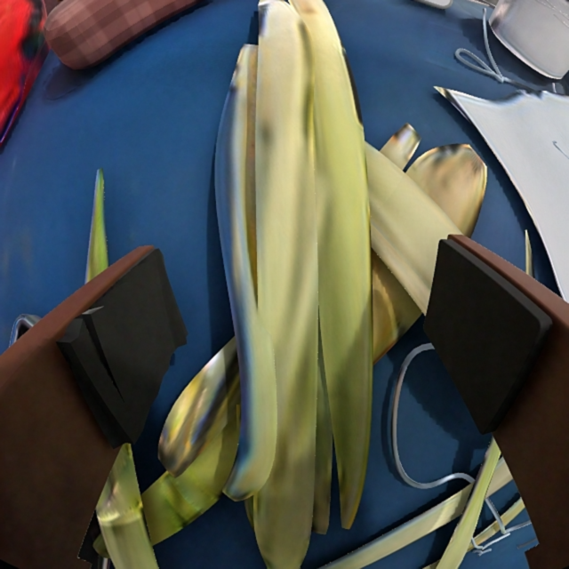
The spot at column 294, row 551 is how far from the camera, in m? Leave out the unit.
0.060

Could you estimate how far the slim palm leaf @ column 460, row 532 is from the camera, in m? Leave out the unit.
0.070

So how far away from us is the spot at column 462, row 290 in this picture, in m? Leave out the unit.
0.050

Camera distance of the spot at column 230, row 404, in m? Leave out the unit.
0.079

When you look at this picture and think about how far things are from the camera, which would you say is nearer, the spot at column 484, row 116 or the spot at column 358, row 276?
spot at column 358, row 276

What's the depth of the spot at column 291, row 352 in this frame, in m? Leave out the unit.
0.071

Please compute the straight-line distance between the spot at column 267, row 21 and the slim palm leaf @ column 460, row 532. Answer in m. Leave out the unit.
0.249

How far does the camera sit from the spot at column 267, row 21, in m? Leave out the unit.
0.102

